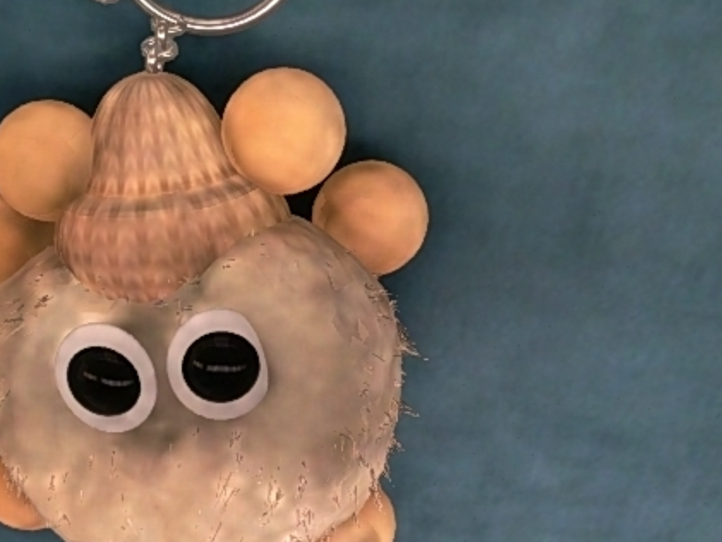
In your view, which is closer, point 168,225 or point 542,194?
point 168,225

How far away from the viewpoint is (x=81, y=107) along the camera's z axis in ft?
0.504

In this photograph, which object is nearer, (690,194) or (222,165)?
(222,165)

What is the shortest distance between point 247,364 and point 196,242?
1.8cm

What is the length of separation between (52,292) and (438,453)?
0.081 m

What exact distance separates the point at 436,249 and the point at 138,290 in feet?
0.179

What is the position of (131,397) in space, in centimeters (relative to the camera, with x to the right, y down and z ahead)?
(-3.1, 1.7, 13.7)

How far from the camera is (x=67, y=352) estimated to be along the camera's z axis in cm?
13.7

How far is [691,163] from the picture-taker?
0.556 ft

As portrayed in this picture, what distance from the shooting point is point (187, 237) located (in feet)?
0.447

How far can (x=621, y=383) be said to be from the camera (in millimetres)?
187

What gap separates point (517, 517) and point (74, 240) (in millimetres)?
105

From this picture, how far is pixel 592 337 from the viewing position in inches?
7.18

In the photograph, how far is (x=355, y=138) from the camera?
16.1 cm

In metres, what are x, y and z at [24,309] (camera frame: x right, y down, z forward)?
(-0.048, 0.005, 0.143)

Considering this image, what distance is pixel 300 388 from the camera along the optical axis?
14.1 centimetres
